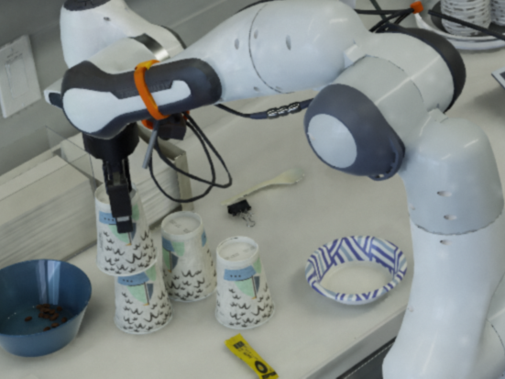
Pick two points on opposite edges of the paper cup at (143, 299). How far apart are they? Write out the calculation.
Actual size ≈ 7.9 cm
Edge pixels: (115, 309), (166, 292)
Apparent size = sqrt((166 - 115)^2 + (309 - 292)^2) = 54 px
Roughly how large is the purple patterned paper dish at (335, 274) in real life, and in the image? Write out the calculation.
Actual size ≈ 15.0 cm
Edge pixels: (305, 270), (406, 270)
Apparent size = 406 - 305 = 101 px
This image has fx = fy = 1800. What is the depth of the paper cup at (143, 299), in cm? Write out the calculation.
Distance = focal length * actual size / apparent size = 1800 * 7.9 / 54 = 263.3 cm
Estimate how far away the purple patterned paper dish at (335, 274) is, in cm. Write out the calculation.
Distance = focal length * actual size / apparent size = 1800 * 15.0 / 101 = 267.3 cm
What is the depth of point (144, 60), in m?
2.248
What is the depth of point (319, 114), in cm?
198.4
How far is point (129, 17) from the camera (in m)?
2.289
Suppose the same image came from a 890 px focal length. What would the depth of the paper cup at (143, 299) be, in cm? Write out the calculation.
Distance = focal length * actual size / apparent size = 890 * 7.9 / 54 = 130.2 cm
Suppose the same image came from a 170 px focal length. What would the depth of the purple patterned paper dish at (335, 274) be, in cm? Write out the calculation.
Distance = focal length * actual size / apparent size = 170 * 15.0 / 101 = 25.2 cm
